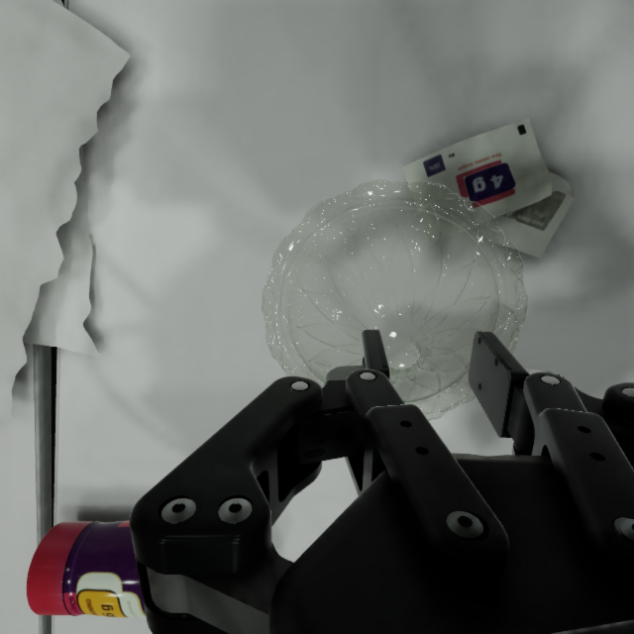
**What is the distance between the camera and the white sugar packet at pixel (498, 163)? Use mm. Just the number.**
189

**Which of the surface at (203, 561) and the surface at (30, 615) is at the greater distance from the camera?**
surface at (30, 615)

**Of the two, the surface at (28, 451) and the surface at (80, 331), which is closest to the camera?**
surface at (80, 331)

**Pick the farther one: the surface at (608, 586) or the surface at (598, 417).**
surface at (598, 417)

**Given 700 mm, is the surface at (9, 575) nearer the camera than that?**
yes

**Could you work out the distance between the surface at (80, 331) and the white sugar packet at pixel (498, 163)? Use mm. Just the number.**
218

